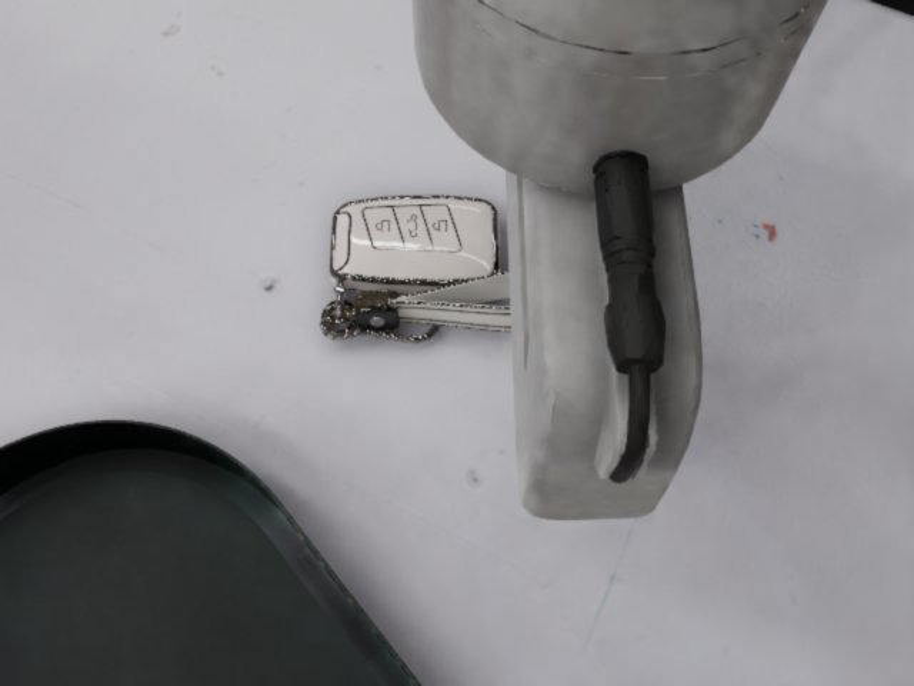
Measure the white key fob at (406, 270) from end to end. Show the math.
Actual size ≈ 6.7 cm
Endpoints: (330, 270), (499, 270)
Size in the image = 499 − 330 = 169 px
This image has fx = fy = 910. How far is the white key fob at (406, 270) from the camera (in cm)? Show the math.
Depth = focal length × actual size ÷ size in the image = 910 × 6.7 ÷ 169 = 36.1 cm
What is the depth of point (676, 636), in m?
0.317
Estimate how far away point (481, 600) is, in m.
0.321
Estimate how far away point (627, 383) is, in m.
0.178
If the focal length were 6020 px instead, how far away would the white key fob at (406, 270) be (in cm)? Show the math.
Depth = focal length × actual size ÷ size in the image = 6020 × 6.7 ÷ 169 = 238.7 cm
